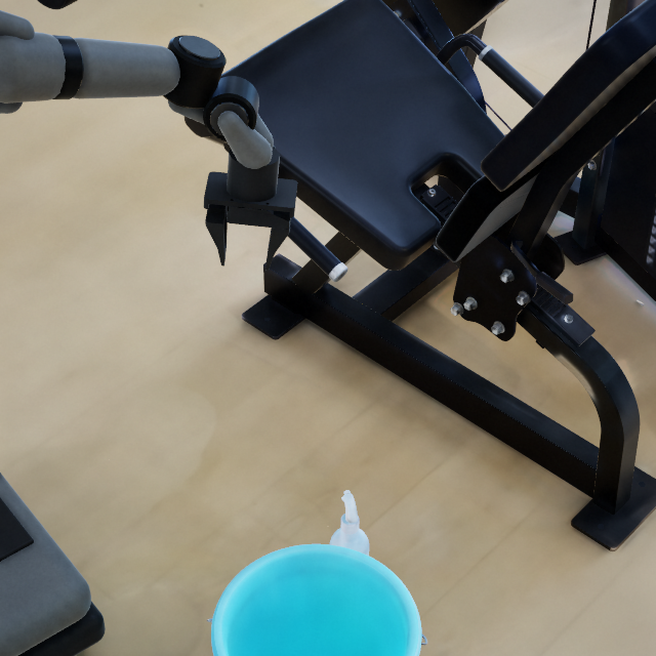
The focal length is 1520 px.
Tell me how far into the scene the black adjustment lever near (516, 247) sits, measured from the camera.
8.3 ft
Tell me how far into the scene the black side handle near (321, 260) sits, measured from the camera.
8.3 ft
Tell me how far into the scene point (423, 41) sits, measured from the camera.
9.8 ft
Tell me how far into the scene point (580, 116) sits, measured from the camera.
7.3 ft
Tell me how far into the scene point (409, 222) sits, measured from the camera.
8.7 ft
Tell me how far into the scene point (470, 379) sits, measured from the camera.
9.7 ft
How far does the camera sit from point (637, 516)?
9.3 ft
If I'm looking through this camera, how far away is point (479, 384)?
9.7 ft
